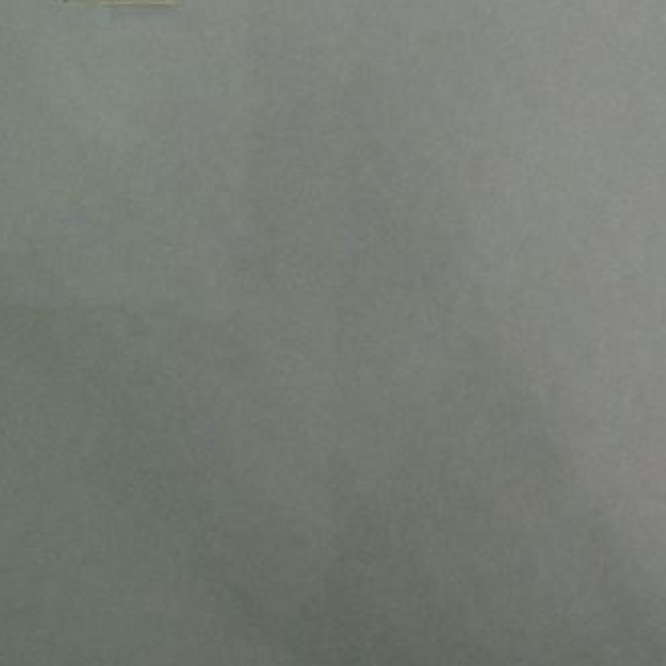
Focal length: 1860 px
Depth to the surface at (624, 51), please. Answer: The depth is 0.058 meters.
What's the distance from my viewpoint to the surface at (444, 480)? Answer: 0.063 meters.
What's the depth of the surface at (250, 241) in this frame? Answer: The depth is 0.060 meters.
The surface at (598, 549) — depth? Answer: Close to 0.064 meters.
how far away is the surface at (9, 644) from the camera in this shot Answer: Depth: 0.066 meters.
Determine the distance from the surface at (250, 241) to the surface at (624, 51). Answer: Just about 0.013 meters.
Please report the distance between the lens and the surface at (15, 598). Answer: Maybe 0.065 meters.
